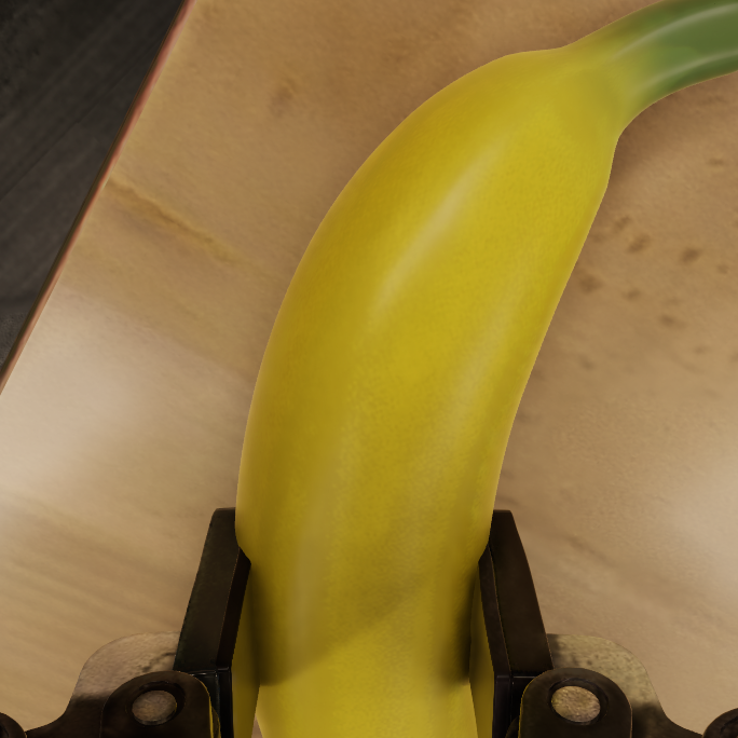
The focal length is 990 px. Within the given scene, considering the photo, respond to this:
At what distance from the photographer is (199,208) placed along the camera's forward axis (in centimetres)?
16.4

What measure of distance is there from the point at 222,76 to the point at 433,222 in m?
0.059

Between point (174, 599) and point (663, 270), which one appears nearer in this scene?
point (663, 270)

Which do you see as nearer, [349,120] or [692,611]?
[349,120]

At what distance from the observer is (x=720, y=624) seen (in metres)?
0.198

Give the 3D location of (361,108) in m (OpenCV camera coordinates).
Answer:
(-0.001, -0.041, 0.158)

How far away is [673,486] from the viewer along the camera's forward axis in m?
0.186

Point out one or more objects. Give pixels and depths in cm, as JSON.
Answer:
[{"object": "yellow banana", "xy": [470, 254], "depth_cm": 11.4}]

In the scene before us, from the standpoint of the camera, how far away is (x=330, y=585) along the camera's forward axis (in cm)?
12.7

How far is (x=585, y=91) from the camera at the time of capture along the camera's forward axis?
12.0 centimetres

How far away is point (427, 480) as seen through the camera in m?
0.122

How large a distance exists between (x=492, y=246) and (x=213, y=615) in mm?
57

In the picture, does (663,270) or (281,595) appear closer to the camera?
(281,595)

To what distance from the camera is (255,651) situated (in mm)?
137

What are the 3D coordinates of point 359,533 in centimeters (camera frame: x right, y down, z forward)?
(-0.1, 2.1, 12.4)

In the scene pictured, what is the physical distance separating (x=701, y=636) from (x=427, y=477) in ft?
0.348

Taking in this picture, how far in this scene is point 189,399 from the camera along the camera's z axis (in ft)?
0.582

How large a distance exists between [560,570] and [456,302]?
0.311 ft
